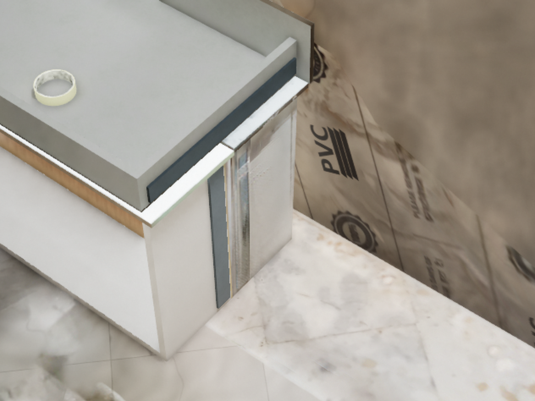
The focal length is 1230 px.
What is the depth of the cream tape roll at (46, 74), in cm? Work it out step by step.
Real span ~ 8.1 cm
Opposite edges: (34, 91), (75, 84)
Span in the image = sqrt((75 - 34)**2 + (91 - 84)**2) = 42 px
Depth = focal length * real span / span in the image = 1230 * 8.1 / 42 = 237.2 cm
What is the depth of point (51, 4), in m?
2.666
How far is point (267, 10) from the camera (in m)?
2.467
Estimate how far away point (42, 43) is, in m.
2.583
